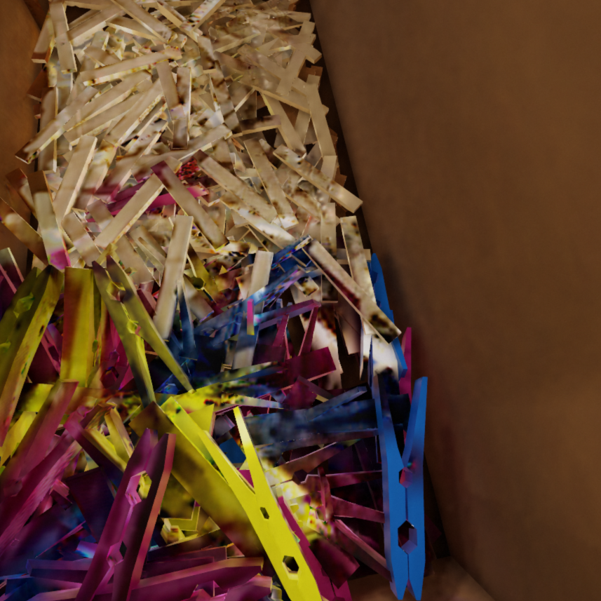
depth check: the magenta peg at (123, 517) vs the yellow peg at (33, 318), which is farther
The yellow peg.

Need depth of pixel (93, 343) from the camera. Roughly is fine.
25 centimetres.

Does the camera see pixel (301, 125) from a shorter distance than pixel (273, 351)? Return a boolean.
False

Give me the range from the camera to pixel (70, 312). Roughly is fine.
24 centimetres.

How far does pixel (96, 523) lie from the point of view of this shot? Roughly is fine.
20 centimetres.

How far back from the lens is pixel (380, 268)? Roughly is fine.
28 centimetres.

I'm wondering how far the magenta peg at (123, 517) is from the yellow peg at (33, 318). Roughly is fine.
10 centimetres.

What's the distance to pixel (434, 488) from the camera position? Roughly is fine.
27 centimetres.

